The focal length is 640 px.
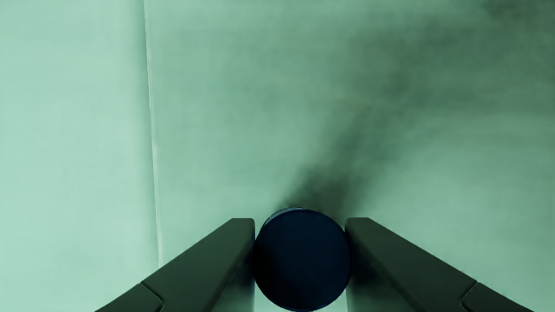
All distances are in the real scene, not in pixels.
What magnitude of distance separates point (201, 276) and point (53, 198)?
3.53 inches

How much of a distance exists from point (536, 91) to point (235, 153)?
0.07 metres

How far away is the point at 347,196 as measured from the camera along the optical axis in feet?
0.47

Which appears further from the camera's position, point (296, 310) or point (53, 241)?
point (53, 241)

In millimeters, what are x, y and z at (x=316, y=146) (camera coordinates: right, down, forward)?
(9, -2, 143)

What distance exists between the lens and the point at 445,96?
0.465ft

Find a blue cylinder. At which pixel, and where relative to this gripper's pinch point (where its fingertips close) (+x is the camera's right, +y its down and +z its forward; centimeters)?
(314, 278), offset (0.3, 0.3, -1.4)

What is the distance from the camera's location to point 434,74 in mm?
141

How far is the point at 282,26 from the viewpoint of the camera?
141mm

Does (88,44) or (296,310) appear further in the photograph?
(88,44)

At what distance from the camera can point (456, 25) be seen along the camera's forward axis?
14.1 cm

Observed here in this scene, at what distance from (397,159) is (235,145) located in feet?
0.12

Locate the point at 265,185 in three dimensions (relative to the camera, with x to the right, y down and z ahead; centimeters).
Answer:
(-0.3, 0.7, 14.3)

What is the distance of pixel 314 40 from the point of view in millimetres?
141

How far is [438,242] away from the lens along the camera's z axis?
14.4 centimetres

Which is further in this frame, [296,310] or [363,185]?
[363,185]

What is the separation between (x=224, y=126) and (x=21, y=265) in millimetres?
64

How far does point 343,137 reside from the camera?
5.61 inches
